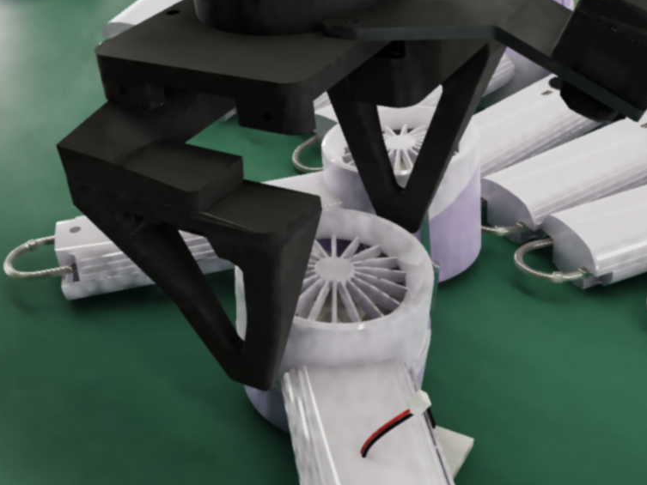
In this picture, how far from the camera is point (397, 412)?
28.8 cm.
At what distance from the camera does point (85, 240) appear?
38.8 cm.
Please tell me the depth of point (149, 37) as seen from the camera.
25.7 cm.
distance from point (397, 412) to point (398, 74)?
9.7 cm.
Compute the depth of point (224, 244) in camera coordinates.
23.5 cm.
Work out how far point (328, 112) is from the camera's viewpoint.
50.3 cm.
